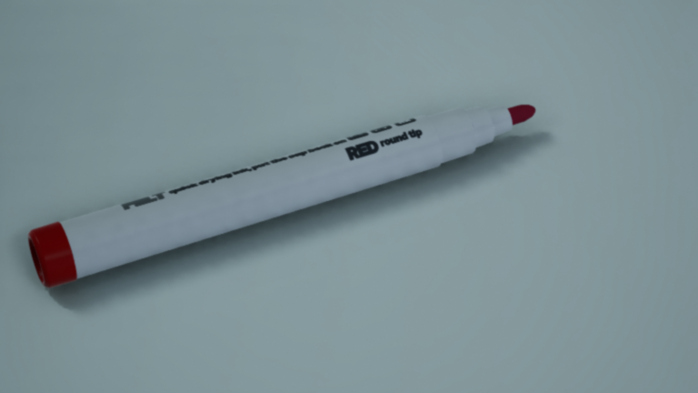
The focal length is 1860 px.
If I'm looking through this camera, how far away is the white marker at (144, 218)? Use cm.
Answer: 40.2 cm
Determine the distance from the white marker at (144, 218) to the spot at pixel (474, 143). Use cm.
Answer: 7.9 cm
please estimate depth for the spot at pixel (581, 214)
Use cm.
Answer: 41.8 cm
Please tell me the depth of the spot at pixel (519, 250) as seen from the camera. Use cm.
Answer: 41.0 cm
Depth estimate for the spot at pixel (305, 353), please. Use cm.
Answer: 38.9 cm
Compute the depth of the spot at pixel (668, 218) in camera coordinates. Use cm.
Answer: 41.6 cm
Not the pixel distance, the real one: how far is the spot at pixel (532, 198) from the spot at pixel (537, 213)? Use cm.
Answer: 0.5 cm
